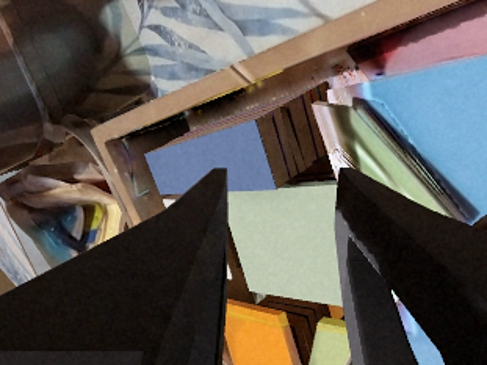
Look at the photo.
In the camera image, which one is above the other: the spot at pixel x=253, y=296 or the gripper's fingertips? the gripper's fingertips
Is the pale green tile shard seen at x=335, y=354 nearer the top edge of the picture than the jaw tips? no
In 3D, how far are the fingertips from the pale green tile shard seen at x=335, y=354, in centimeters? 19.2 cm
